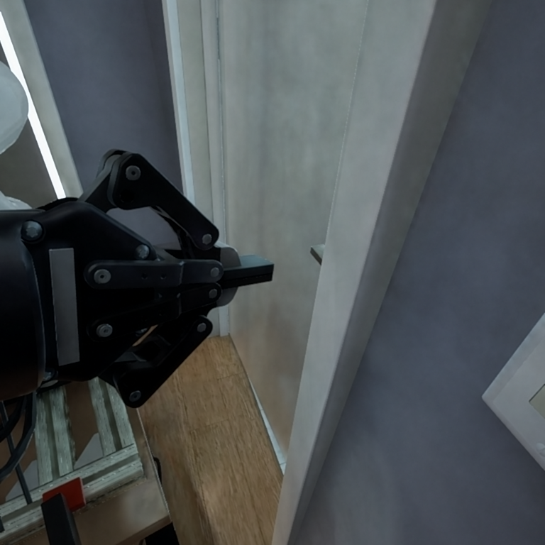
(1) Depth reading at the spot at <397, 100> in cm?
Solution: 19.0 cm
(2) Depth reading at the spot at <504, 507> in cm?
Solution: 20.9 cm
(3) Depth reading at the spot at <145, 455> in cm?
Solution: 51.7 cm
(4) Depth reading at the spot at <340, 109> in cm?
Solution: 51.6 cm
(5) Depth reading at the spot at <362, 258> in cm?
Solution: 25.0 cm
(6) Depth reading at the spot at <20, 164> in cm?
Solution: 110.5 cm
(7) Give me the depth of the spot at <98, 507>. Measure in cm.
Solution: 46.7 cm
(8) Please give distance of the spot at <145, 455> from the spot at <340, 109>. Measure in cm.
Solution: 55.1 cm
